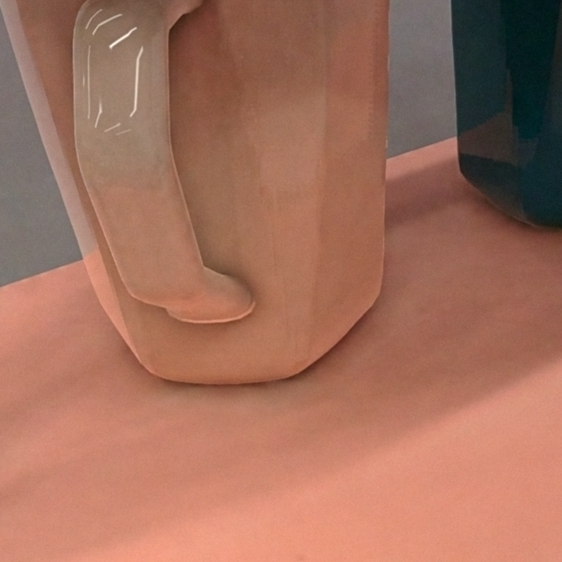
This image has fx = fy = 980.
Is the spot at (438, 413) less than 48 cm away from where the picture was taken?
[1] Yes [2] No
1
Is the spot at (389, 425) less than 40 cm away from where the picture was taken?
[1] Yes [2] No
1
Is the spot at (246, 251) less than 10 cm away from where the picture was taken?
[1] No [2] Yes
1
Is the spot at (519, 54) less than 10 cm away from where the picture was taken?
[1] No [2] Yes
1
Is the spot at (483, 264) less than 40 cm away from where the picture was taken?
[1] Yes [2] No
1
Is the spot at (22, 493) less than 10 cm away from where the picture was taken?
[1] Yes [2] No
2
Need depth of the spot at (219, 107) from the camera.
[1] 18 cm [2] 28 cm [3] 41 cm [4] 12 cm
1
